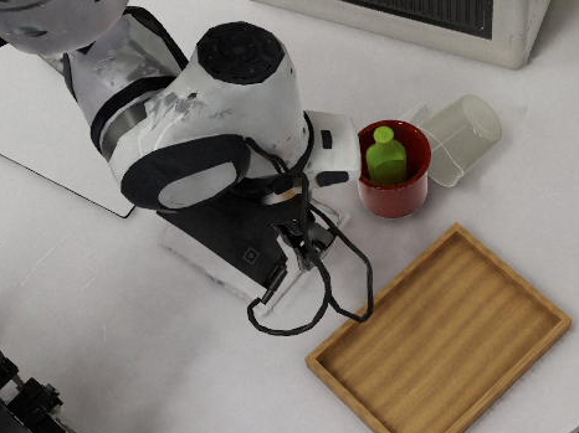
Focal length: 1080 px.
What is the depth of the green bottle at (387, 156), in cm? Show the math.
Actual size ≈ 4.3 cm
Endpoints: (366, 156), (405, 156)
Apparent size = 405 - 366 = 39 px
Depth = focal length · actual size / apparent size = 1080 · 4.3 / 39 = 119.1 cm
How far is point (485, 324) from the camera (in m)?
1.163
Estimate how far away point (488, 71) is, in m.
1.326
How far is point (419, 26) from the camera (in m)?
1.320
